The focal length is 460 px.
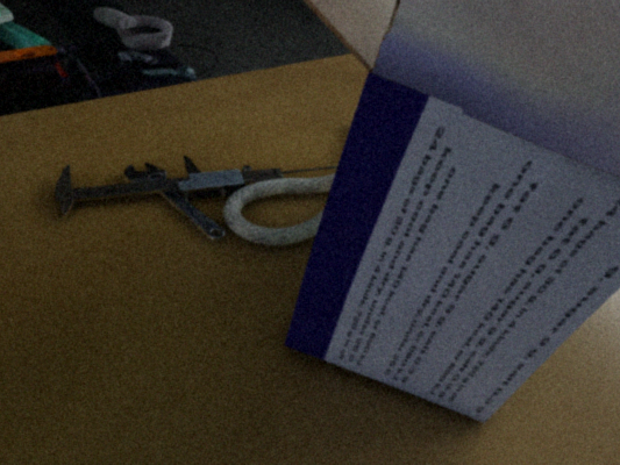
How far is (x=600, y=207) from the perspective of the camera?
217 mm

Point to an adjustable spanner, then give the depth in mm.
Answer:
[172,198], 481 mm

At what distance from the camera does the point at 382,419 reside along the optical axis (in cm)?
34.2

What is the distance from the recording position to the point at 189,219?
465 mm

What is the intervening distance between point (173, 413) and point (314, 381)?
105 millimetres

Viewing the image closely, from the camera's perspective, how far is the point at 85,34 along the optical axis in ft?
2.792

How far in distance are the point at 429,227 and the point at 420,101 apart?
0.242 ft

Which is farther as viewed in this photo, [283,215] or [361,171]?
[283,215]

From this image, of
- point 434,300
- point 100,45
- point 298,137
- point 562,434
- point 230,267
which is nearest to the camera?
point 434,300

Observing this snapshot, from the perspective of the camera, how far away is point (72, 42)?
790 millimetres

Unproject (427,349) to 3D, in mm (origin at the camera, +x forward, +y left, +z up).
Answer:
(321, -82, -82)

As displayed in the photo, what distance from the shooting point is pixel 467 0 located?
7.42 inches

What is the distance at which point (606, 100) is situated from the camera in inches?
7.35

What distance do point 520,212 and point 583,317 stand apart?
0.263 feet

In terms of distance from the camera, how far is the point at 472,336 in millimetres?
299

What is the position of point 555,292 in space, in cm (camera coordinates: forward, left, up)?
(25.6, -13.7, -3.3)

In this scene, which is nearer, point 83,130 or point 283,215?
point 283,215

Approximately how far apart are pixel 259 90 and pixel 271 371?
19.57 inches

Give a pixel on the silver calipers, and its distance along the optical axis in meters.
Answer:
(226, 183), 0.502 meters
